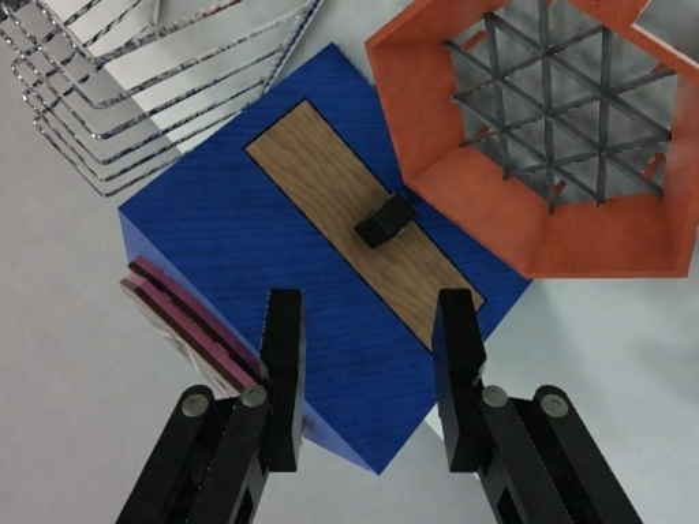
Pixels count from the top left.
From the viewpoint of this photo, point (397, 246) is 0.23 metres away.
The camera depth at the silver wire plate shelf at (131, 44) is 0.16 metres.
Seen from the camera, point (219, 517) lies at a depth of 0.08 metres.
Looking at the striped brown disc at (146, 298) and point (646, 384), what sits nearer the lens is the striped brown disc at (146, 298).
Seen from the camera, the sieve at (422, 135) lies at a depth of 0.20 metres.
Along the camera's viewing axis, point (281, 262) is 0.21 metres out.
